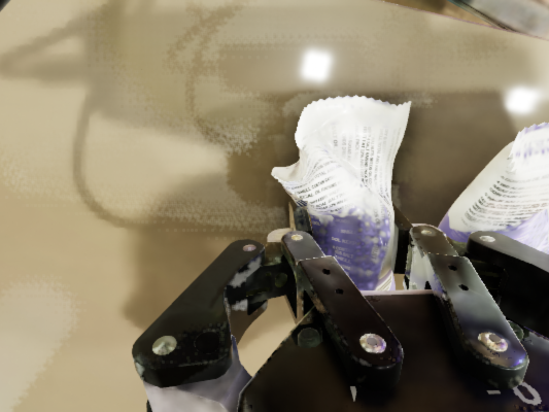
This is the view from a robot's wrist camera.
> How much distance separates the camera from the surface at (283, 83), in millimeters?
Somewhere near 148 millimeters.
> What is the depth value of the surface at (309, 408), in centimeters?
Around 6.4 centimeters.
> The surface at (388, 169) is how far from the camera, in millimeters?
Approximately 148 millimeters.
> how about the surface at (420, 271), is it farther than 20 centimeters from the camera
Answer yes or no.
No
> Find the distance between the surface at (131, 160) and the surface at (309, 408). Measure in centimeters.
I get 13.9 centimeters.
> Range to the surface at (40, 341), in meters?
Close to 0.202 meters.
